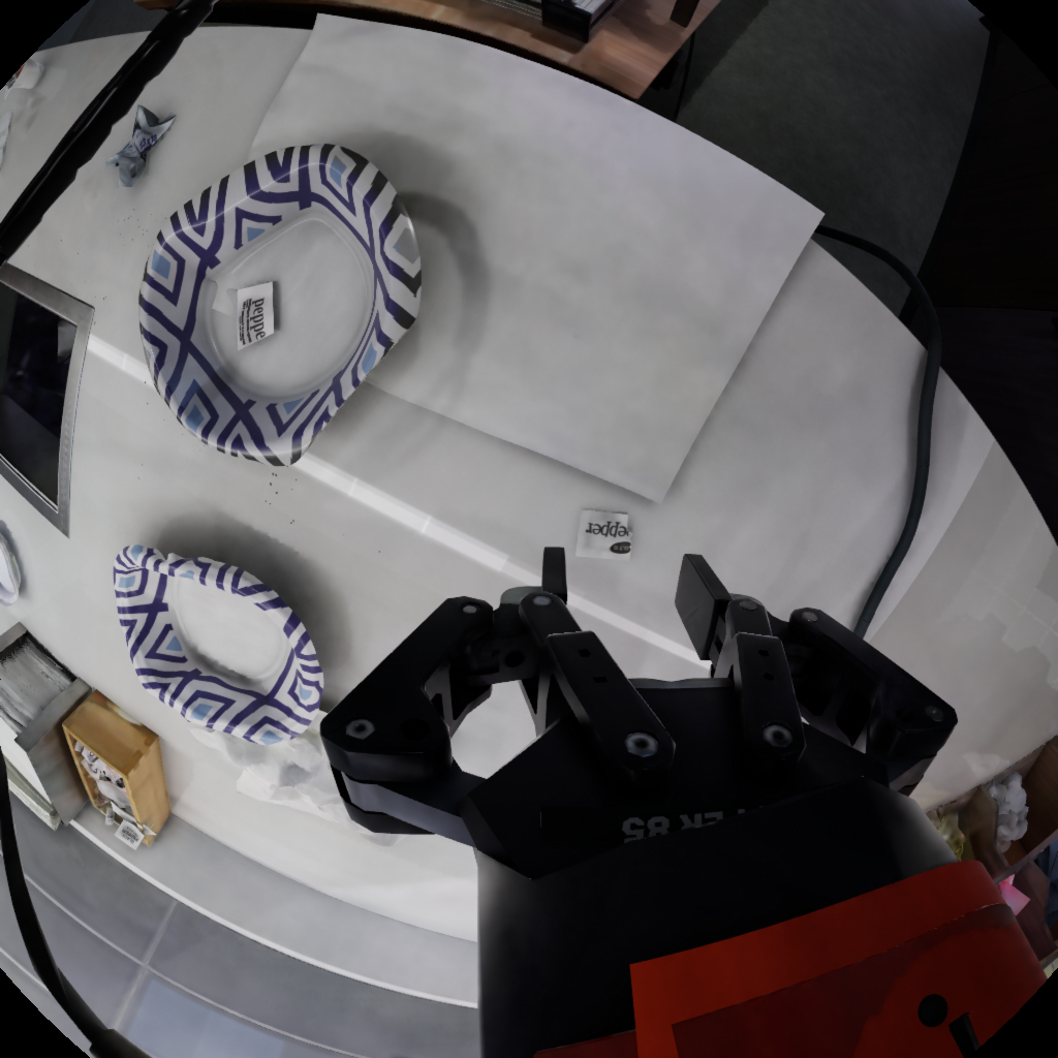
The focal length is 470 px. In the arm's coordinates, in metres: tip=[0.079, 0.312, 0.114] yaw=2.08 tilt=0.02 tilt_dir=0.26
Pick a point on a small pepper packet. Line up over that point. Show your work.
Small pepper packet: pixel (593, 526)
Spot straight below the gripper: (601, 514)
Offset right in the picture: about -0.003 m
Offset up in the picture: about -0.007 m
Picture right, in the arm's axes = (cos(yaw), sin(yaw)) = (cos(2.08), sin(2.08)) = (-0.487, 0.873)
Picture up, in the arm's axes = (-sin(yaw), cos(yaw)) = (-0.873, -0.487)
Move = offset right * picture right + offset up * picture up = -0.003 * (-0.487, 0.873) + (-0.007) * (-0.873, -0.487) = (0.008, 0.001) m
Target = tip + move = (0.079, 0.312) + (0.008, 0.001) = (0.087, 0.313) m
Length of the move = sqrt(0.008^2 + 0.001^2) = 0.008 m
Lined up already (within 0.02 m)? 0.008 < 0.02, so yes
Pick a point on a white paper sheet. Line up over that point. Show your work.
White paper sheet: pixel (537, 317)
Spot straight below the gripper: (601, 514)
Offset right in the picture: about -0.035 m
Offset up in the picture: about 0.093 m
Picture right, in the arm's axes = (cos(yaw), sin(yaw)) = (cos(2.08), sin(2.08)) = (-0.487, 0.873)
Picture up, in the arm's axes = (-sin(yaw), cos(yaw)) = (-0.873, -0.487)
Move = offset right * picture right + offset up * picture up = -0.035 * (-0.487, 0.873) + 0.093 * (-0.873, -0.487) = (-0.064, -0.076) m
Target = tip + move = (0.079, 0.312) + (-0.064, -0.076) = (0.015, 0.236) m
Length of the move = sqrt((-0.064)^2 + (-0.076)^2) = 0.099 m
Lined up already (within 0.02 m)? 0.099 >= 0.02, so no
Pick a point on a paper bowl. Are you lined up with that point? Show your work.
Paper bowl: pixel (308, 208)
Spot straight below the gripper: (601, 514)
Offset right in the picture: about -0.145 m
Offset up in the picture: about 0.150 m
Picture right, in the arm's axes = (cos(yaw), sin(yaw)) = (cos(2.08), sin(2.08)) = (-0.487, 0.873)
Picture up, in the arm's axes = (-sin(yaw), cos(yaw)) = (-0.873, -0.487)
Move = offset right * picture right + offset up * picture up = -0.145 * (-0.487, 0.873) + 0.150 * (-0.873, -0.487) = (-0.060, -0.200) m
Target = tip + move = (0.079, 0.312) + (-0.060, -0.200) = (0.019, 0.112) m
Length of the move = sqrt((-0.060)^2 + (-0.200)^2) = 0.209 m
Lined up (within 0.02 m)? 0.209 >= 0.02, so no
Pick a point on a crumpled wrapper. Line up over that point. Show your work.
Crumpled wrapper: pixel (127, 178)
Spot straight below the gripper: (601, 514)
Offset right in the picture: about -0.284 m
Offset up in the picture: about 0.205 m
Picture right, in the arm's axes = (cos(yaw), sin(yaw)) = (cos(2.08), sin(2.08)) = (-0.487, 0.873)
Picture up, in the arm's axes = (-sin(yaw), cos(yaw)) = (-0.873, -0.487)
Move = offset right * picture right + offset up * picture up = -0.284 * (-0.487, 0.873) + 0.205 * (-0.873, -0.487) = (-0.041, -0.348) m
Target = tip + move = (0.079, 0.312) + (-0.041, -0.348) = (0.038, -0.036) m
Length of the move = sqrt((-0.041)^2 + (-0.348)^2) = 0.350 m
Lined up already (within 0.02 m)? 0.350 >= 0.02, so no
